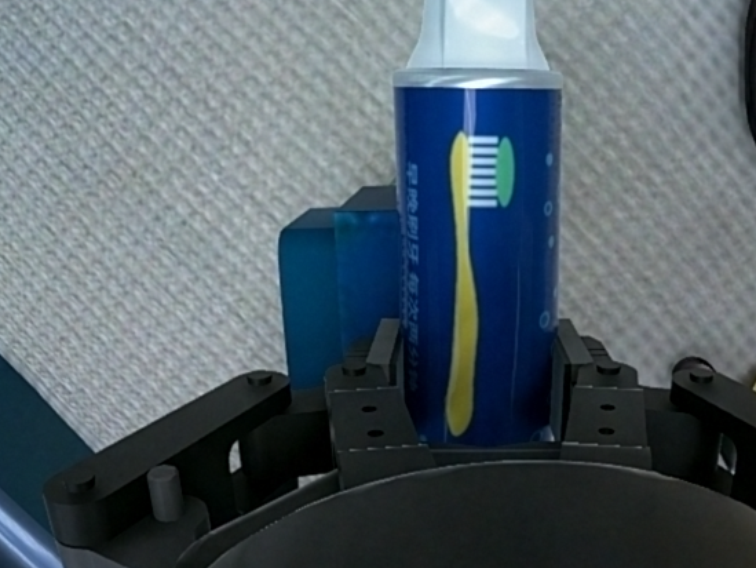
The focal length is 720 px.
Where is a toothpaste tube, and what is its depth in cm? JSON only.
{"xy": [463, 237], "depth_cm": 14.9}
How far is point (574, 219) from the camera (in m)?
0.33
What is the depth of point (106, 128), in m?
0.32
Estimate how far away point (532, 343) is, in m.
0.16
